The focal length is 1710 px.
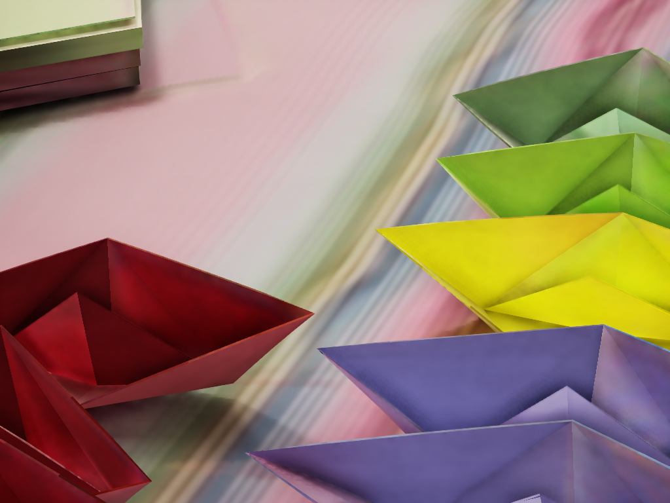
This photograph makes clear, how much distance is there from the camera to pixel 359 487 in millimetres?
267

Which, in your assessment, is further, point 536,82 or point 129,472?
point 536,82

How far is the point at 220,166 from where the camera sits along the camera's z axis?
408 millimetres

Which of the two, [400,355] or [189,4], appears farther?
[189,4]

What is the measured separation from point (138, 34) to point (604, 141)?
5.22 inches

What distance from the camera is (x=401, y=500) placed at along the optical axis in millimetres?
269

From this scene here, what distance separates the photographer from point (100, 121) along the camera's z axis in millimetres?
429

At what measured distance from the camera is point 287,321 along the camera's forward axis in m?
0.300

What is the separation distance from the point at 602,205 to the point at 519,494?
0.343 feet

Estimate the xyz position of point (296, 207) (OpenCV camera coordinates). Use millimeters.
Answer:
(-9, -10, 392)

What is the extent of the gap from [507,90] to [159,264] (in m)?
0.107

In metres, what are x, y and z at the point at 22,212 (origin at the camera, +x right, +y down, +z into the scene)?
(-0.072, -0.009, 0.393)

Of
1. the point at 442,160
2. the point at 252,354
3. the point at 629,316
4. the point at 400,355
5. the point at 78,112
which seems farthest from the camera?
the point at 78,112

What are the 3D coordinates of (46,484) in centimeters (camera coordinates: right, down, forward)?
(-4.2, 3.4, 25.0)

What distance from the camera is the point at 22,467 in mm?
253

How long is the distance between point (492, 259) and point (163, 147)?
107mm

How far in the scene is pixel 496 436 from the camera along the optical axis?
10.20 inches

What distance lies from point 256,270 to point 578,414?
0.363ft

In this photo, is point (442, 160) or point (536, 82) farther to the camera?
point (536, 82)

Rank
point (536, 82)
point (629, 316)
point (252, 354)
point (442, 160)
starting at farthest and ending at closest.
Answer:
1. point (536, 82)
2. point (442, 160)
3. point (629, 316)
4. point (252, 354)

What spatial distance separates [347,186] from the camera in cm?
39.9

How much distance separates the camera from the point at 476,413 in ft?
0.951

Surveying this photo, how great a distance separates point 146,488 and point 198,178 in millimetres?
127
